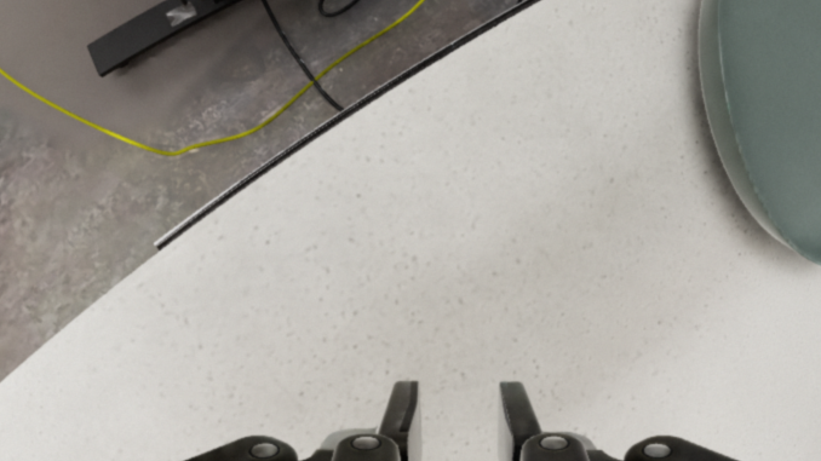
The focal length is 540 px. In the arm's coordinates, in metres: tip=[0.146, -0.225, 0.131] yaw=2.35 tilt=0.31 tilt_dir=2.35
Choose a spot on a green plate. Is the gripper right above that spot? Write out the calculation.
Green plate: pixel (786, 110)
Where the gripper would land: (384, 320)
Error right in the picture ~ 0.260 m
Error up in the picture ~ 0.114 m
Picture right, in the arm's axes = (cos(yaw), sin(yaw)) = (cos(2.35), sin(2.35)) = (-0.703, 0.711)
Picture up, in the arm's axes = (-sin(yaw), cos(yaw)) = (-0.711, -0.703)
Move = error right * picture right + error up * picture up = 0.260 * (-0.703, 0.711) + 0.114 * (-0.711, -0.703) = (-0.264, 0.105) m
Goal = tip + move = (0.146, -0.225) + (-0.264, 0.105) = (-0.118, -0.120) m
Distance to move = sqrt((-0.264)**2 + 0.105**2) = 0.284 m
Lined up (within 0.02 m)? 0.284 >= 0.02, so no
